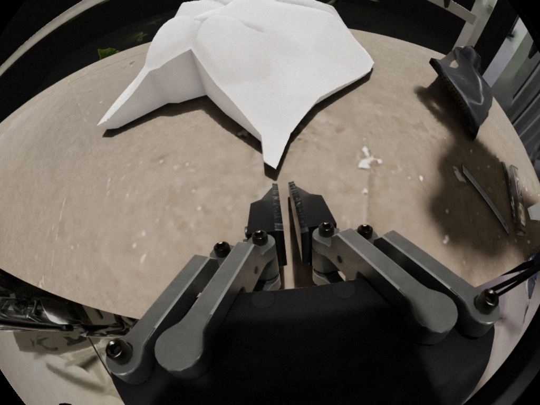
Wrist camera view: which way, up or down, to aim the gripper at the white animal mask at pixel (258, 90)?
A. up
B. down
A
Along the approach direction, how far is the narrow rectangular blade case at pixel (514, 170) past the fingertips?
1.1 centimeters
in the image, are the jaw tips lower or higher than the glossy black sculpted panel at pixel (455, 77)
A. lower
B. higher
A
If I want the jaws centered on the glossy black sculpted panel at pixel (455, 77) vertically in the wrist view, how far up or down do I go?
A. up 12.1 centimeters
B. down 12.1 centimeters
A
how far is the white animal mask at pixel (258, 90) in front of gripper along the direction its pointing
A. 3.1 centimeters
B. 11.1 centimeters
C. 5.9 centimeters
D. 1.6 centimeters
A
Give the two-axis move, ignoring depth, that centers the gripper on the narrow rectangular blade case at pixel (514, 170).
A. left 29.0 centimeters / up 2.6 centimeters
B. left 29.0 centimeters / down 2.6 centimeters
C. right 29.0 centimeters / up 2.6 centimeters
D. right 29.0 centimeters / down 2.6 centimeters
C
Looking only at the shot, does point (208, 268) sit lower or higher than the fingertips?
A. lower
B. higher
A
